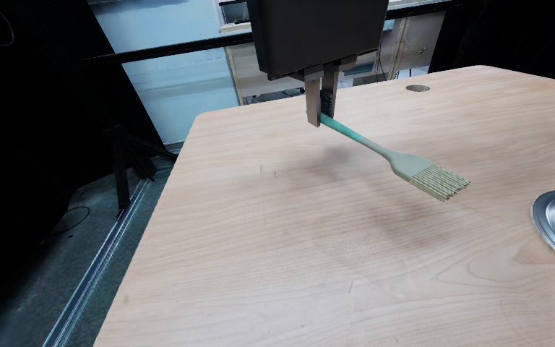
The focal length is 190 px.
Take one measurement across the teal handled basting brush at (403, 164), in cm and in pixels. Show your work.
True span ≈ 15.5 cm
Edges: (320, 122), (457, 192)
Span in pixels = √((457 - 320)² + (192 - 122)²) = 154 px
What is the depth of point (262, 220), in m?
0.219
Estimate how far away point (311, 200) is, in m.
0.233
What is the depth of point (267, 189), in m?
0.256
